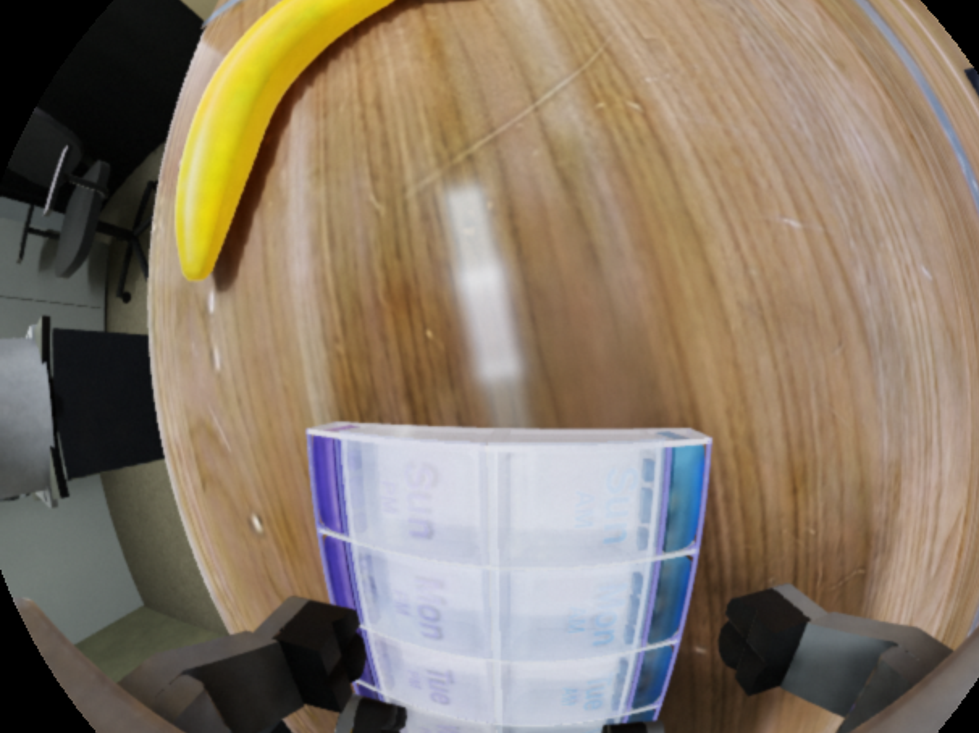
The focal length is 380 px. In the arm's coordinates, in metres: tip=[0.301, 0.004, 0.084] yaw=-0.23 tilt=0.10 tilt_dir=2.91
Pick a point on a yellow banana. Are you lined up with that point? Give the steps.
Yellow banana: at (265, 65)
Going straight down, the gripper lands at: (550, 593)
Error right in the picture ≈ -0.110 m
Error up in the picture ≈ 0.180 m
Picture right, in the arm's axes = (cos(yaw), sin(yaw)) = (cos(-0.23), sin(-0.23)) = (0.974, -0.228)
Picture up, in the arm's axes = (-sin(yaw), cos(yaw)) = (0.228, 0.974)
Move = error right × picture right + error up × picture up = -0.110 × (0.974, -0.228) + 0.180 × (0.228, 0.974) = (-0.066, 0.200) m
Goal = tip + move = (0.301, 0.004) + (-0.066, 0.200) = (0.235, 0.204) m
Length of the move = √((-0.066)² + 0.200²) = 0.211 m
Lined up (within 0.02 m)? 0.211 ≥ 0.02, so no
